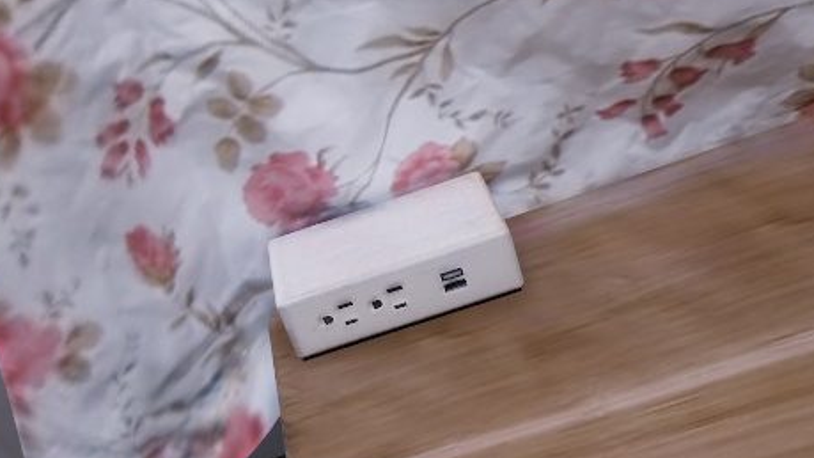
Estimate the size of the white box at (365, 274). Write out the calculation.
True span ~ 14.0 cm
Opposite edges: (276, 304), (508, 227)
Apparent span = sqrt((508 - 276)**2 + (304 - 227)**2) = 244 px
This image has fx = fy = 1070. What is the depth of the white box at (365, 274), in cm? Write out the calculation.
Distance from the camera = focal length * true span / apparent span = 1070 * 14.0 / 244 = 61.4 cm
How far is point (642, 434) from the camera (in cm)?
52.2
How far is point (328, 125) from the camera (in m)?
0.64
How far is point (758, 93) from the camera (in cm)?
65.5
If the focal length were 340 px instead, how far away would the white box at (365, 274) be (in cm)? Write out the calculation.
Distance from the camera = focal length * true span / apparent span = 340 * 14.0 / 244 = 19.5 cm
